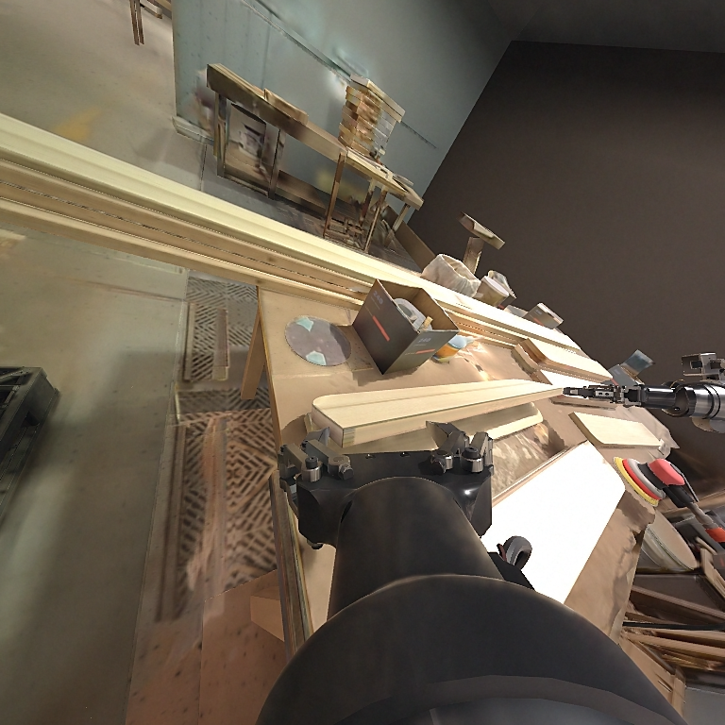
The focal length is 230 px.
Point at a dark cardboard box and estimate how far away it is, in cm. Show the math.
Position in the image: (380, 342)
Edge pixels: (369, 290), (428, 359)
Size in the image = sqrt((428 - 369)^2 + (359 - 290)^2) = 91 px
Physical size: about 18.0 cm
Distance = focal length * physical size / size in the image = 230 * 18.0 / 91 = 45.5 cm
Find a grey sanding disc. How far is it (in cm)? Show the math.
Position in the image: (333, 346)
Edge pixels: (286, 325), (349, 356)
Size in the image = sqrt((349 - 286)^2 + (356 - 325)^2) = 70 px
Physical size: about 12.2 cm
Distance = focal length * physical size / size in the image = 230 * 12.2 / 70 = 40.1 cm
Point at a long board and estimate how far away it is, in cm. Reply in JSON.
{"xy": [75, 227], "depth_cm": 30.6}
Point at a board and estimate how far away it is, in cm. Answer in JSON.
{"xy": [598, 426], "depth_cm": 72.3}
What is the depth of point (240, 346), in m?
1.220
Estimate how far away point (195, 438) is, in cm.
86.6
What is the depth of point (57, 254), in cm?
109.7
